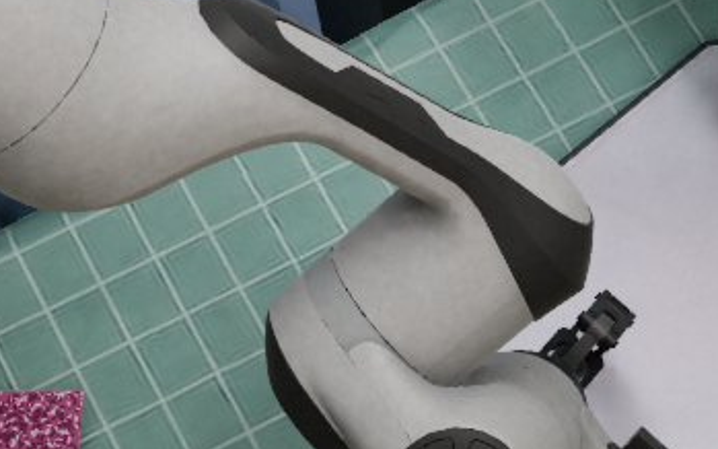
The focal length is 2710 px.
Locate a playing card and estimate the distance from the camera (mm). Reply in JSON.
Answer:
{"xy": [21, 427], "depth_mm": 1698}

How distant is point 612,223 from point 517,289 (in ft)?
1.273

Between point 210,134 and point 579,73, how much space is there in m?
0.588

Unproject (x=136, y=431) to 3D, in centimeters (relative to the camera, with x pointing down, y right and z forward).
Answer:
(12.9, -13.9, 169.2)

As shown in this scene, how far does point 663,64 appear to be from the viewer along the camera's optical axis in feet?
5.846

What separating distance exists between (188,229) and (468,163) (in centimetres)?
47.9

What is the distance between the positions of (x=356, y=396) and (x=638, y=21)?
1.787 ft

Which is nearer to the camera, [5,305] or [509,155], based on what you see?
[509,155]

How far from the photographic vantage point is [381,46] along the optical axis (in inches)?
71.16

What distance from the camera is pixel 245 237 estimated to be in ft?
5.743

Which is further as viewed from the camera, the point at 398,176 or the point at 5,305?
the point at 5,305

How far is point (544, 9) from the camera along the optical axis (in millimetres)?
1811

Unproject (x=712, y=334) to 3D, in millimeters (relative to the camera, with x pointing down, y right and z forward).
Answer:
(68, 219, 1669)

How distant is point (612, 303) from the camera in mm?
1571

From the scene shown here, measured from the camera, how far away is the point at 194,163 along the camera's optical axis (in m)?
1.246

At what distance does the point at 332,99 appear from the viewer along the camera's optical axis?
1262 millimetres

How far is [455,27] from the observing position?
1811 mm
